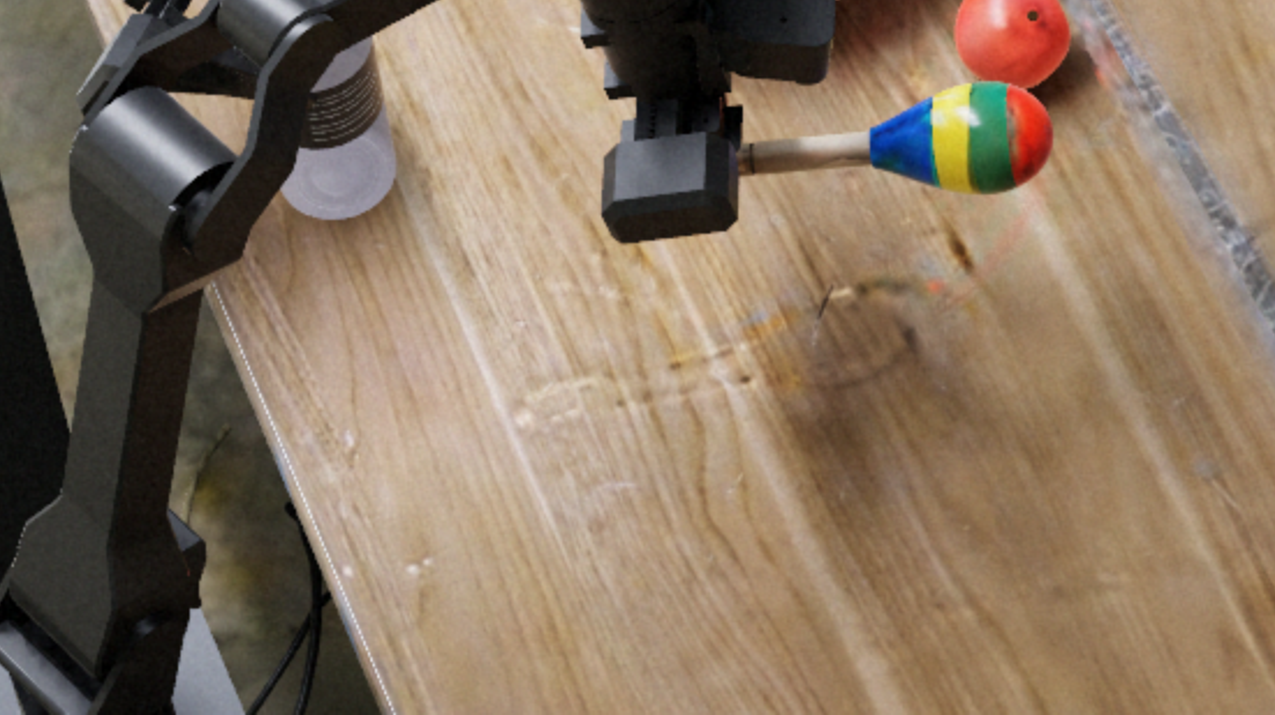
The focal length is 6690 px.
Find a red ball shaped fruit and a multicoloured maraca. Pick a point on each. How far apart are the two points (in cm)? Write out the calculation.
Red ball shaped fruit: pixel (998, 19), depth: about 335.6 cm
Multicoloured maraca: pixel (970, 156), depth: about 318.6 cm
Difference across the image: about 7.2 cm
Depth difference = 335.6 - 318.6 = 17.0 cm
Straight-line distance = sqrt(difference across the image^2 + depth difference^2) = sqrt(7.2^2 + 17.0^2) = 18.5 cm
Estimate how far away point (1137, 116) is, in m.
3.380
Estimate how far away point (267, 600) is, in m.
4.298
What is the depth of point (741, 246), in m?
3.353
